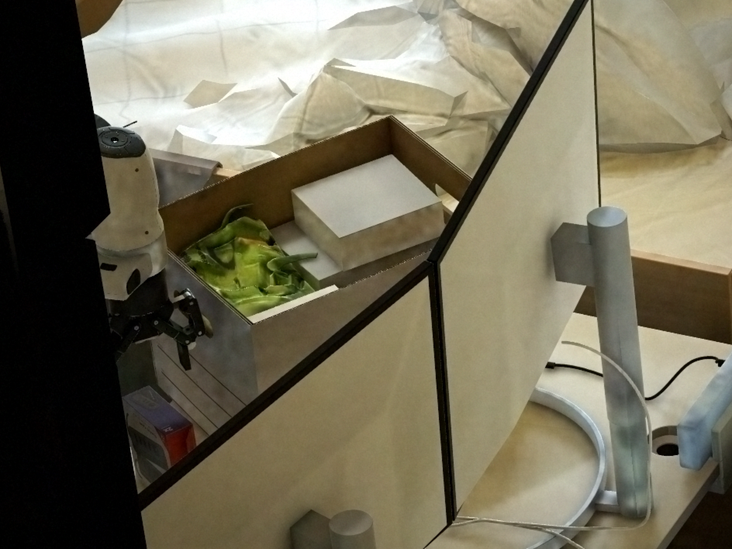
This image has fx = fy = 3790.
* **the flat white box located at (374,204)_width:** 0.17 m.
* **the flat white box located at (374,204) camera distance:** 4.92 m.
